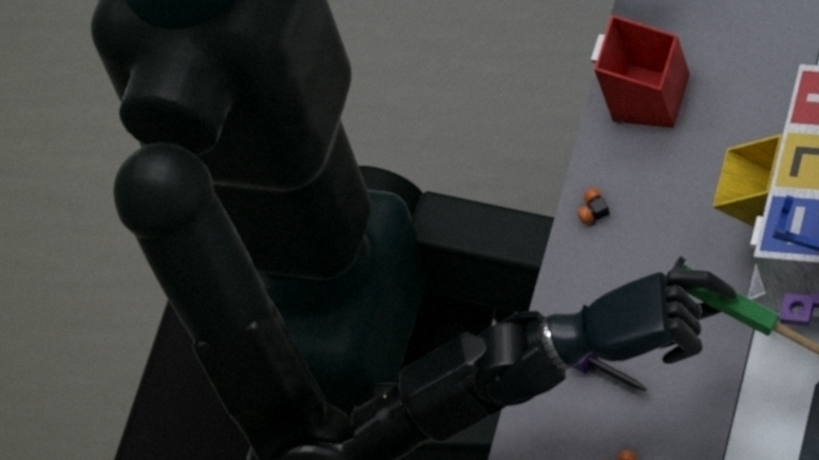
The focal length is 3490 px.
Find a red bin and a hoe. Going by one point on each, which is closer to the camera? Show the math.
Red bin: pixel (628, 68), depth ~ 377.9 cm
Hoe: pixel (749, 313), depth ~ 341.3 cm
Comparison: 341.3 < 377.9
Closer: hoe
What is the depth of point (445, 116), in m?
4.757
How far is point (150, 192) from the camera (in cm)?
329.4
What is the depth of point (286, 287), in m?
3.758
